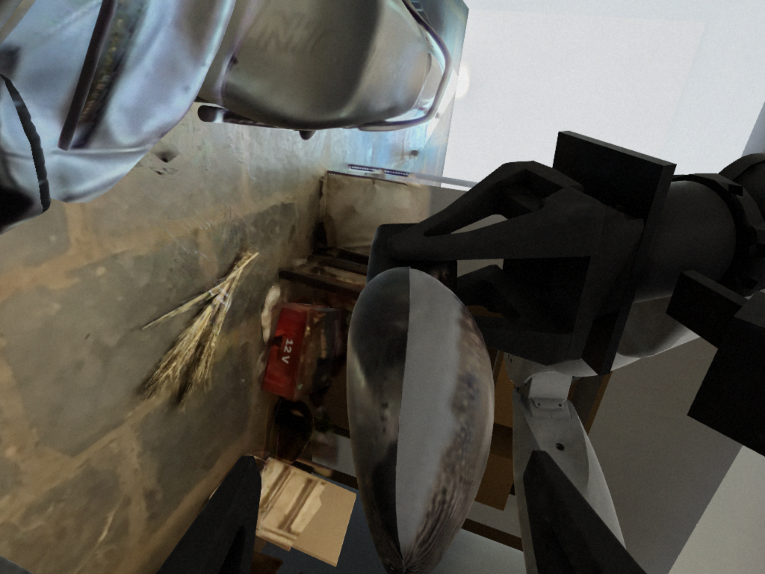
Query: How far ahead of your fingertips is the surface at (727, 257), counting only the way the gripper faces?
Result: 10.1 centimeters or so.
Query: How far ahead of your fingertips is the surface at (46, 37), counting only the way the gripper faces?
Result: 23.1 centimeters or so.
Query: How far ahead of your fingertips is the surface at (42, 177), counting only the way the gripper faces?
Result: 19.7 centimeters or so.
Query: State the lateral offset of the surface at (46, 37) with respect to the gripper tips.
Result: It's 20.1 centimeters left.
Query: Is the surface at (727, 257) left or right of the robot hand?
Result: Pretty sure it's right.
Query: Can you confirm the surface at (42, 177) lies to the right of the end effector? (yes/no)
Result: no
